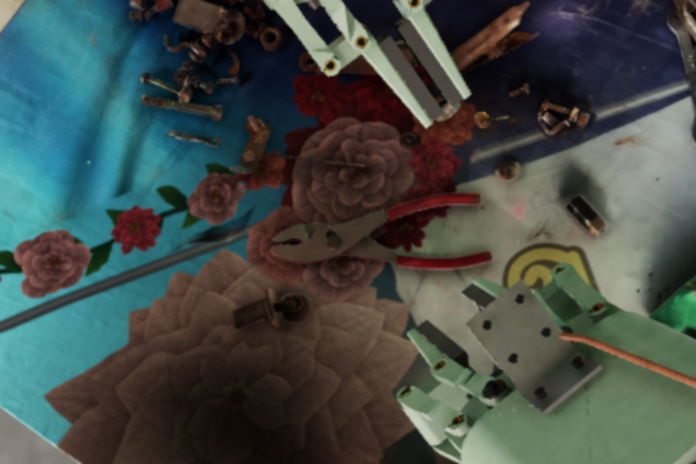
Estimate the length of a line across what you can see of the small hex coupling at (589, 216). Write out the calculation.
Real size ≈ 3.3 cm
Edges: (572, 199), (603, 231)
Size in pixels = √((603 − 572)² + (231 − 199)²) = 45 px
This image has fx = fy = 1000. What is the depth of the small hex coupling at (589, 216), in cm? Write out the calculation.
Distance from the camera = focal length × real size / size in pixels = 1000 × 3.3 / 45 = 73.3 cm
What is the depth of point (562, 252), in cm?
74.8
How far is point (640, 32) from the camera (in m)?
0.787
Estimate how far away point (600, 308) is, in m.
0.405
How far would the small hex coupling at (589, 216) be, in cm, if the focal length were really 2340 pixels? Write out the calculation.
Distance from the camera = focal length × real size / size in pixels = 2340 × 3.3 / 45 = 171.6 cm
